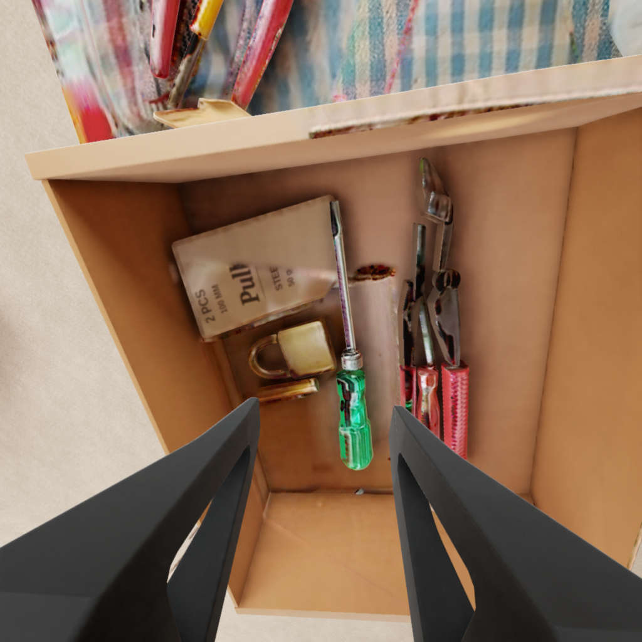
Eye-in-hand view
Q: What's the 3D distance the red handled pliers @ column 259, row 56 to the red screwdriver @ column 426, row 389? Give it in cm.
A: 20.3 cm
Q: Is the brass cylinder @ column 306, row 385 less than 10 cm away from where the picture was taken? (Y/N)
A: N
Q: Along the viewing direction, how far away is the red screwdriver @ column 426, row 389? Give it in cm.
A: 22.4 cm
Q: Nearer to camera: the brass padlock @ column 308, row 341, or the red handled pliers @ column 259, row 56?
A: the red handled pliers
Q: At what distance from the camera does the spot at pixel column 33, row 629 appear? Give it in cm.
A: 3.6 cm
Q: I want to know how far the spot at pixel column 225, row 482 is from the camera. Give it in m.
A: 0.098 m
